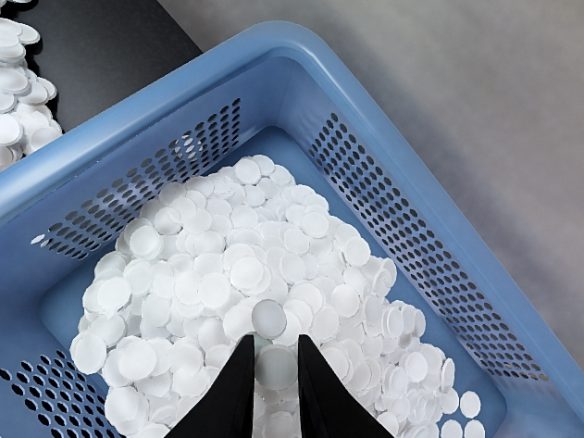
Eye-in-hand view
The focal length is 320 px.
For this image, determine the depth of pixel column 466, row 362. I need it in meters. 0.217 meters from the camera.
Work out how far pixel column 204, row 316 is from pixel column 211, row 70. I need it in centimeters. Looks like 10.2 centimeters.
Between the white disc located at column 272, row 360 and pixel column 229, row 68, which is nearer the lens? Looks like the white disc located at column 272, row 360.
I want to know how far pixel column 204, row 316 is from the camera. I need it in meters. I'd say 0.138 meters.
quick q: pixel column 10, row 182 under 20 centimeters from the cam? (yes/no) Yes
